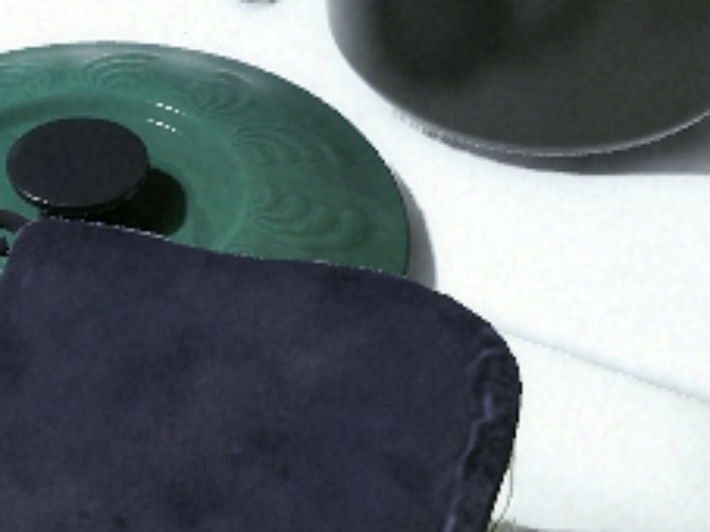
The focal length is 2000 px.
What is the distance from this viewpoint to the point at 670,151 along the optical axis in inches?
31.20

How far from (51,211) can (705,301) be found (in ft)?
0.769

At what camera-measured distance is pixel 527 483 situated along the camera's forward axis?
65.5cm

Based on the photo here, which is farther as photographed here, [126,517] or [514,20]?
[514,20]

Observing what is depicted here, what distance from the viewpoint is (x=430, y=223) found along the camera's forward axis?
764 mm

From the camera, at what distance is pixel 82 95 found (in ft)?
2.526

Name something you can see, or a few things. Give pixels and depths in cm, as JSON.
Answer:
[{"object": "dark cloth", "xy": [154, 389], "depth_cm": 54.7}]

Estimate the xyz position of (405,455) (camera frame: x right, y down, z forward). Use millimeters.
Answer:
(13, 49, 529)

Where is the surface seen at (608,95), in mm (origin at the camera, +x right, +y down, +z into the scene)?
(94, -64, 758)

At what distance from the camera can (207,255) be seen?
58.6 centimetres

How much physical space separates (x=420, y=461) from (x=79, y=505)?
0.090 m

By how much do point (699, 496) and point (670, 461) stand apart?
1.6 centimetres

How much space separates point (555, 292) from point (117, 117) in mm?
179

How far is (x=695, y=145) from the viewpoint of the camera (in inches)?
31.30

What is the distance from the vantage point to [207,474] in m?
0.530

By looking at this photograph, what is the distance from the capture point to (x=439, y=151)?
2.609ft
